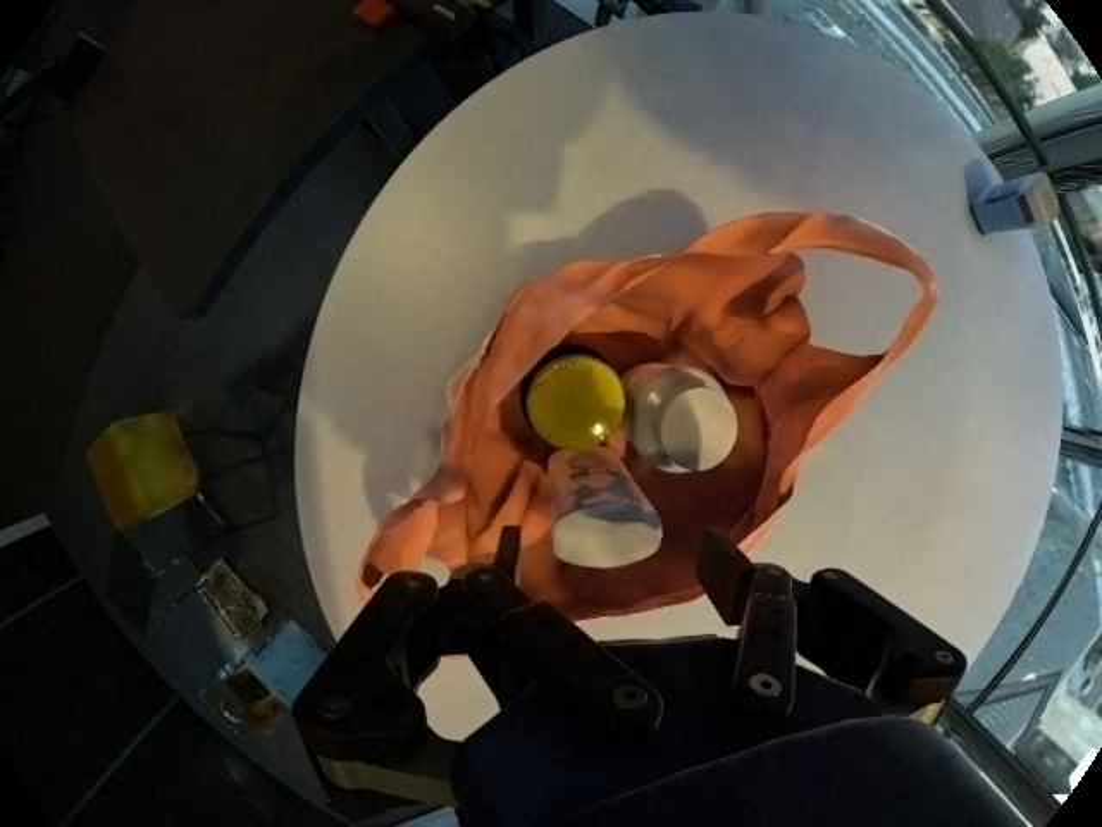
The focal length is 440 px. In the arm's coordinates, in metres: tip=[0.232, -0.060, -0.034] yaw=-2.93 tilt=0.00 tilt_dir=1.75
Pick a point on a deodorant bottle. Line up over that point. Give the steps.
Deodorant bottle: pixel (596, 462)
Spot straight below the gripper: (604, 531)
Gap right in the picture ≈ 0.005 m
Gap up in the picture ≈ 0.010 m
Picture right, in the arm's axes = (cos(yaw), sin(yaw)) = (cos(-2.93), sin(-2.93)) = (-0.978, -0.210)
Picture up, in the arm's axes = (-sin(yaw), cos(yaw)) = (0.210, -0.978)
Move = gap right × picture right + gap up × picture up = 0.005 × (-0.978, -0.210) + 0.010 × (0.210, -0.978) = (-0.003, -0.011) m
Target = tip + move = (0.232, -0.060) + (-0.003, -0.011) = (0.229, -0.071) m
Length of the move = √((-0.003)² + (-0.011)²) = 0.011 m
Already lined up (within 0.02 m)? 0.011 < 0.02, so yes
